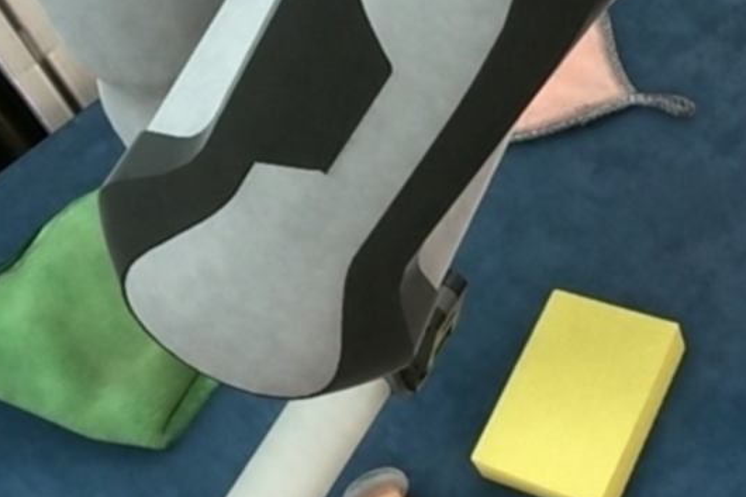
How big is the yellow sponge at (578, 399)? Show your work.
True size ≈ 10.0 cm
Edges: (537, 496), (619, 308)
Size in the image = √((619 − 537)² + (496 − 308)²) = 205 px
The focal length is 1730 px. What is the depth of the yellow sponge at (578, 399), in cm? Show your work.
Distance from the camera = focal length × true size ÷ size in the image = 1730 × 10.0 ÷ 205 = 84.4 cm
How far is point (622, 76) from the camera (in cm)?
95.6
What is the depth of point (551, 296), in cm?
85.7
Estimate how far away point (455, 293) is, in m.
0.683
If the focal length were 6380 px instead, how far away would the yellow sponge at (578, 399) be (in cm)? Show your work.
Distance from the camera = focal length × true size ÷ size in the image = 6380 × 10.0 ÷ 205 = 311.2 cm
